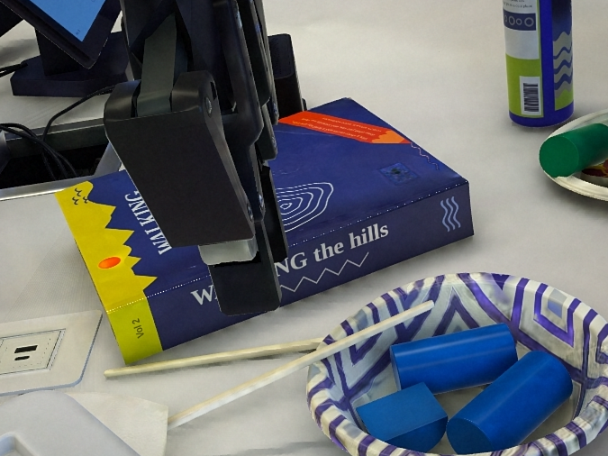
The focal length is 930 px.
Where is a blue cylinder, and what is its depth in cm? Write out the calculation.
Location: (512, 400)
Opposite edges: (489, 385), (530, 433)
Apparent size = √((530 − 489)² + (433 − 385)²) = 63 px
Real size ≈ 2.9 cm
Depth = focal length × real size ÷ apparent size = 930 × 2.9 ÷ 63 = 42.8 cm
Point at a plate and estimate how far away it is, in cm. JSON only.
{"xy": [589, 189], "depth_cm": 60.6}
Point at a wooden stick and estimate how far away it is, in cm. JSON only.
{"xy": [222, 396], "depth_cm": 46.6}
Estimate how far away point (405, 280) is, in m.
0.582
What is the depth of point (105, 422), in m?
0.456
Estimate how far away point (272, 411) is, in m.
0.496
